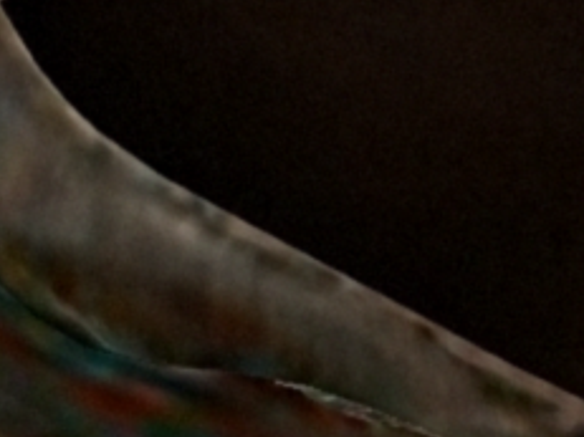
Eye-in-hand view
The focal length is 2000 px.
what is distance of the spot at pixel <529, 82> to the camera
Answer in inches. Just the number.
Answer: 9.0
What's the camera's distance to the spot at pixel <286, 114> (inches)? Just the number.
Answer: 8.8
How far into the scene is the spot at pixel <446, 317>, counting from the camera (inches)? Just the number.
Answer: 9.6
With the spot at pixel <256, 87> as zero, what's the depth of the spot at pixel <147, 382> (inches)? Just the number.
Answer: -2.0
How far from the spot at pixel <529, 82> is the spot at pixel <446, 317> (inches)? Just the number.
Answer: 1.3
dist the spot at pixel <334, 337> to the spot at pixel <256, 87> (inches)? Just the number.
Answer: 1.8
